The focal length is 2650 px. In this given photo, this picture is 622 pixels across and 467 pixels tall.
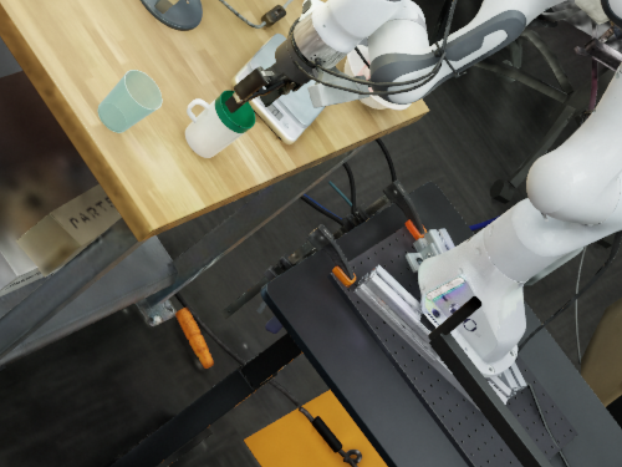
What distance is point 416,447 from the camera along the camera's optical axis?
13.706ft

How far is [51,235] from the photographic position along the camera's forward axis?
4649mm

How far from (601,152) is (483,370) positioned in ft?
1.441

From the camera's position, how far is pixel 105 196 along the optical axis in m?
4.748

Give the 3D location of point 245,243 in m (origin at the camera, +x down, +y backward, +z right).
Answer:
(0.021, -5.534, -0.137)

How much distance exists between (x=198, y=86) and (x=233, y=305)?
0.375 m

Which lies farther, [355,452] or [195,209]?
[355,452]

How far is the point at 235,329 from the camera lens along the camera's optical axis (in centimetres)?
535.7

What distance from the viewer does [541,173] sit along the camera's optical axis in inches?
160.16

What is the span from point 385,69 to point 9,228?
3.010 ft

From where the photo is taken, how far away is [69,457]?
15.831 feet

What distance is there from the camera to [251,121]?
4.316m

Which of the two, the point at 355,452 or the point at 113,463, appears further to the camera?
the point at 355,452

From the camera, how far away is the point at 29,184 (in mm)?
4787

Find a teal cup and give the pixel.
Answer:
(125, 100)

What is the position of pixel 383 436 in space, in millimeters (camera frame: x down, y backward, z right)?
(317, -4138, 114)

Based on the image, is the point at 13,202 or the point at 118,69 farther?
the point at 13,202

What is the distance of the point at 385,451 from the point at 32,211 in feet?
3.155
